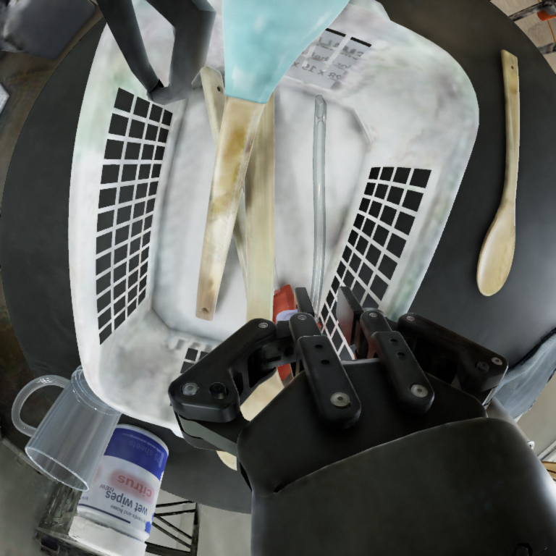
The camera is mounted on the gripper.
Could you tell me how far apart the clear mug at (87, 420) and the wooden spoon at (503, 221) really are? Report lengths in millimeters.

About 523mm apart.

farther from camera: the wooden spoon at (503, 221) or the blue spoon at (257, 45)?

The wooden spoon lies farther out.

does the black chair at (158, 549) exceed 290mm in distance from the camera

Yes

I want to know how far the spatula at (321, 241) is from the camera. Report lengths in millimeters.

Roughly 183mm.

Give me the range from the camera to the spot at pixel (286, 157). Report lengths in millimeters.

The camera is 210mm from the spot at pixel (286, 157).

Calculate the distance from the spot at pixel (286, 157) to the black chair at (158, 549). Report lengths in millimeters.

Straight line: 1189mm.

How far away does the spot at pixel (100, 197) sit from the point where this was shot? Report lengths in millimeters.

215mm from the camera.

